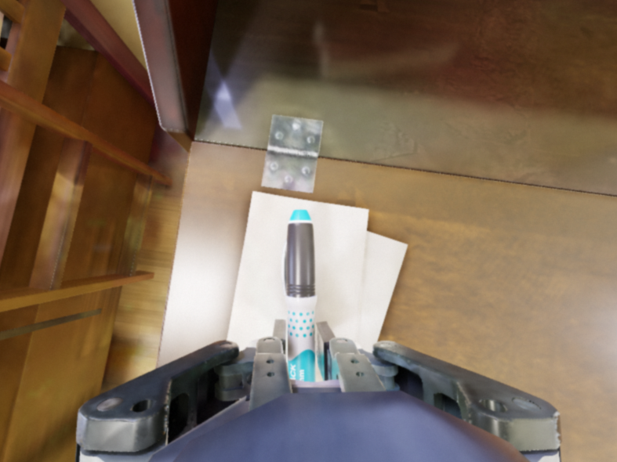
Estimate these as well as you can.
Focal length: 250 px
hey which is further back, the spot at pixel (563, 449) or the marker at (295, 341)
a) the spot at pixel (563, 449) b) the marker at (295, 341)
a) the spot at pixel (563, 449)
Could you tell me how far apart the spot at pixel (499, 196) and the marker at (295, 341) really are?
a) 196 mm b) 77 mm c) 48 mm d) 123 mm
a) 196 mm
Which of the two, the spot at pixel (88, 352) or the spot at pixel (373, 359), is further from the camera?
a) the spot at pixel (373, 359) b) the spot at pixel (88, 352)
b) the spot at pixel (88, 352)
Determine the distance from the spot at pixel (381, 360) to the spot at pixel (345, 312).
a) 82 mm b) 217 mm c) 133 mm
a) 82 mm
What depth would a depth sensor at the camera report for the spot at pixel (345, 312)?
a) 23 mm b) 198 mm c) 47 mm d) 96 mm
b) 198 mm
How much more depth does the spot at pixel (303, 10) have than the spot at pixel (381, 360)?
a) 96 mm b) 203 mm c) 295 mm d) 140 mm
a) 96 mm
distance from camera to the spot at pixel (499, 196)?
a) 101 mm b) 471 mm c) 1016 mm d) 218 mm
d) 218 mm
